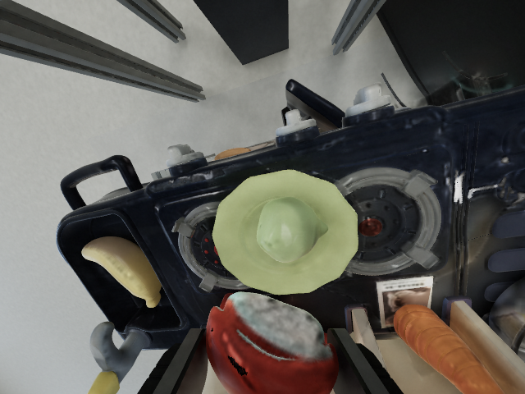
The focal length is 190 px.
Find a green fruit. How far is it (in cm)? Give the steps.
Location: (293, 222)
Edge pixels: (263, 208), (311, 250)
Apparent span = √((311 − 263)² + (250 − 208)²) = 64 px
Real span ≈ 3.5 cm
Distance = focal length × real span / apparent span = 190 × 3.5 / 64 = 10.4 cm
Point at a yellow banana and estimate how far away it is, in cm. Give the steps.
Location: (139, 270)
Edge pixels: (95, 239), (160, 289)
Apparent span = √((160 − 95)² + (289 − 239)²) = 82 px
Real span ≈ 8.0 cm
Distance = focal length × real span / apparent span = 190 × 8.0 / 82 = 18.5 cm
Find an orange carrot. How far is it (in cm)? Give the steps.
Location: (450, 349)
Edge pixels: (434, 368), (462, 340)
Apparent span = √((462 − 434)² + (368 − 340)²) = 40 px
Real span ≈ 2.7 cm
Distance = focal length × real span / apparent span = 190 × 2.7 / 40 = 12.8 cm
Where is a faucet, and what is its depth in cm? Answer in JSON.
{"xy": [122, 357], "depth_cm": 18.7}
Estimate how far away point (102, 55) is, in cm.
28.7
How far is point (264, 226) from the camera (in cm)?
10.0
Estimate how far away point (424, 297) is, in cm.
14.8
